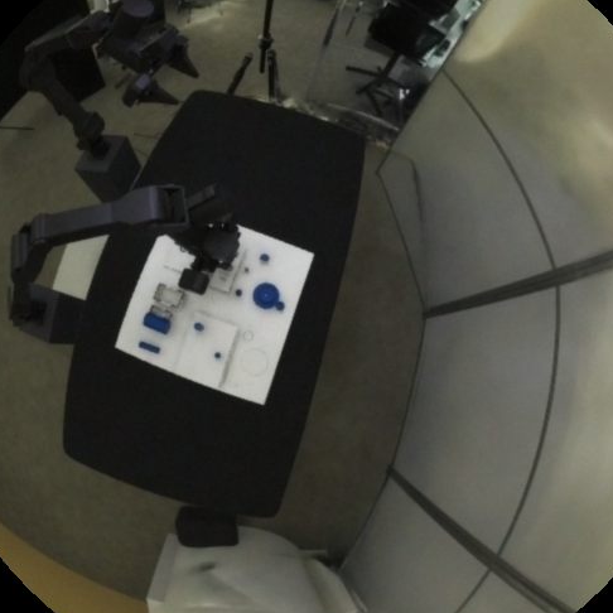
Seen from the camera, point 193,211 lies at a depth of 0.403 m.
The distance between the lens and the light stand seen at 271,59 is 0.677 m.
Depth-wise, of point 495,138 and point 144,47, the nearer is point 144,47.
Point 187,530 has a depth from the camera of 0.960 m.
